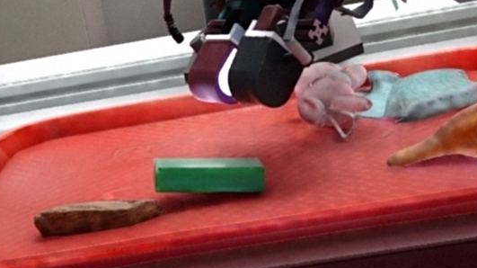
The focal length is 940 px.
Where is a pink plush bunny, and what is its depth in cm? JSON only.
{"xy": [326, 80], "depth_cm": 63.1}
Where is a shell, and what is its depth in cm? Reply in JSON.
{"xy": [466, 129], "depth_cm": 51.3}
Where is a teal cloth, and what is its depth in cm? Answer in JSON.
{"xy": [408, 101], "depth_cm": 61.6}
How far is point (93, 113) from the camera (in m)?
0.74
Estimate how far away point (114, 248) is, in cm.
45.3
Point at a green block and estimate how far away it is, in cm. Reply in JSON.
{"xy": [165, 175], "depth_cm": 52.5}
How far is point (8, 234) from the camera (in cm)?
54.5
